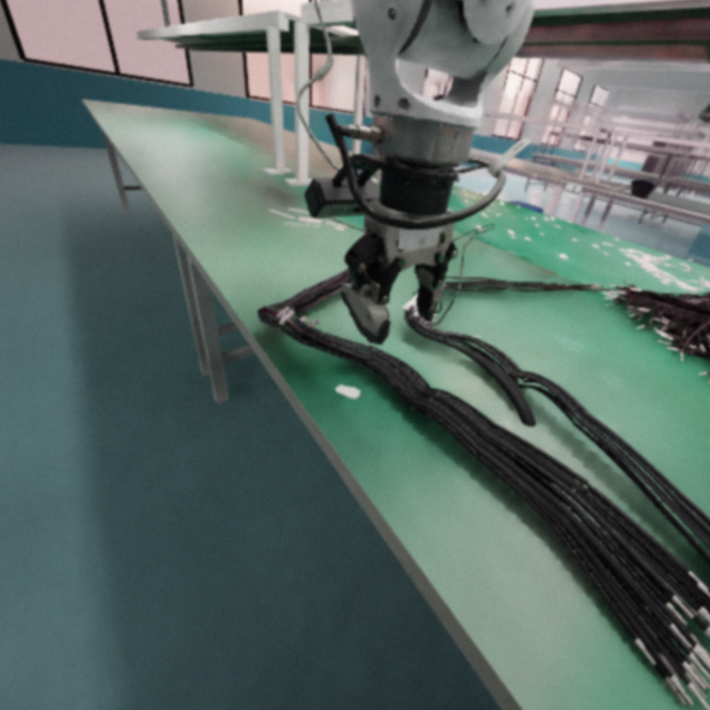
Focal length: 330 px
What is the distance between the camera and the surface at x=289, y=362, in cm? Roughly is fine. 39 centimeters
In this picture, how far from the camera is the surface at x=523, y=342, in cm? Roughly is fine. 43 centimeters
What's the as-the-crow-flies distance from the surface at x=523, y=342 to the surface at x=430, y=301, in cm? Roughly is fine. 21 centimeters
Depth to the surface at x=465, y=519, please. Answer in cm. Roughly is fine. 26 centimeters
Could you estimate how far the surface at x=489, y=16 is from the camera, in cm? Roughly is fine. 13 centimeters
